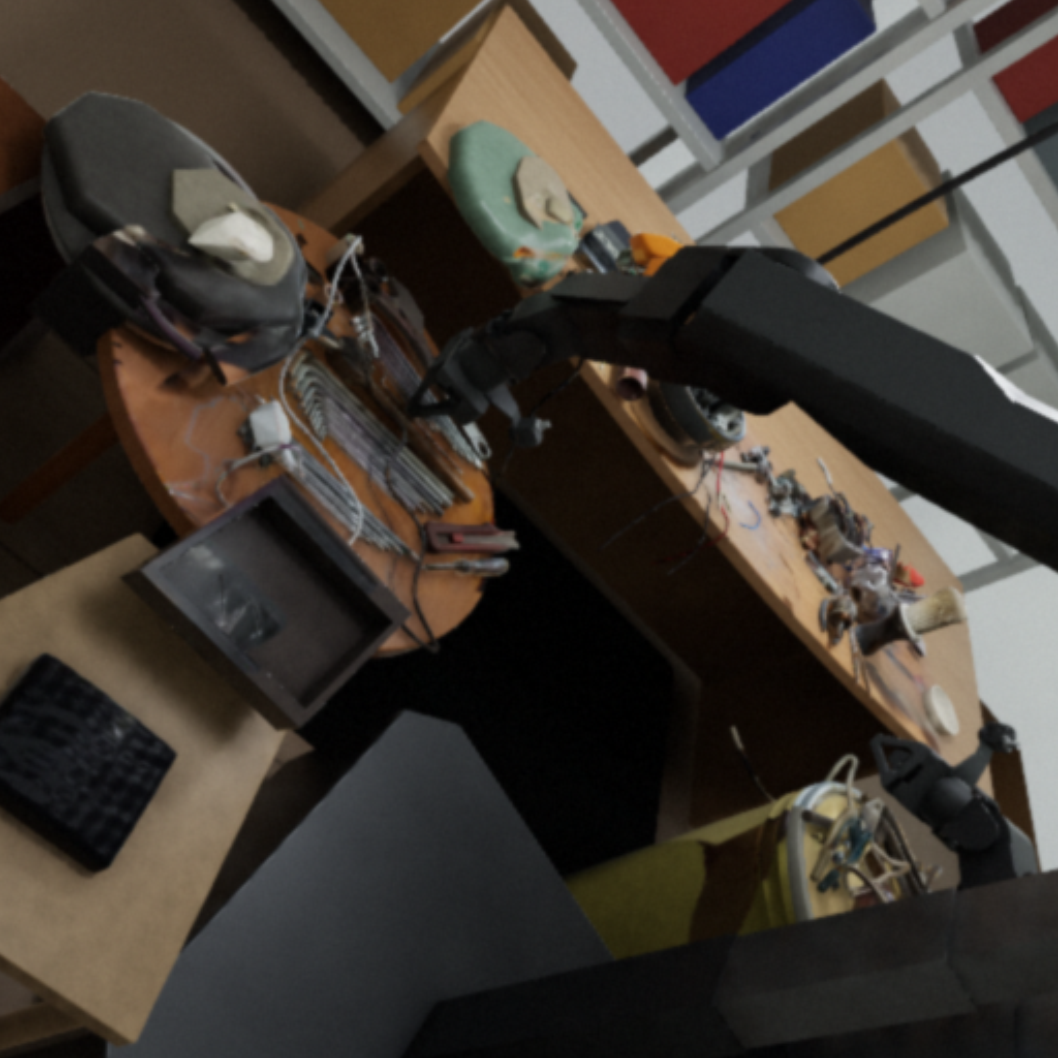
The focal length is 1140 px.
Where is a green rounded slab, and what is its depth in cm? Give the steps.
Location: (509, 180)
Endpoints: (455, 132), (566, 262)
Span in pixels = sqrt((566 - 455)^2 + (262 - 132)^2) = 171 px
True span ≈ 18.5 cm
Depth = focal length * true span / span in pixels = 1140 * 18.5 / 171 = 123.3 cm
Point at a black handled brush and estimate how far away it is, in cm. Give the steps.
Location: (939, 608)
Endpoints: (857, 641), (964, 602)
Span in pixels = sqrt((964 - 857)^2 + (641 - 602)^2) = 114 px
True span ≈ 14.6 cm
Depth = focal length * true span / span in pixels = 1140 * 14.6 / 114 = 146.0 cm
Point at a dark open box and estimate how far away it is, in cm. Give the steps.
Location: (271, 527)
Endpoints: (200, 524), (352, 675)
Span in pixels = sqrt((352 - 200)^2 + (675 - 524)^2) = 214 px
True span ≈ 18.1 cm
Depth = focal length * true span / span in pixels = 1140 * 18.1 / 214 = 96.4 cm
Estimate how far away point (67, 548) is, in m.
1.327
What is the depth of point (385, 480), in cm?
119.1
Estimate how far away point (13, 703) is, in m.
0.811
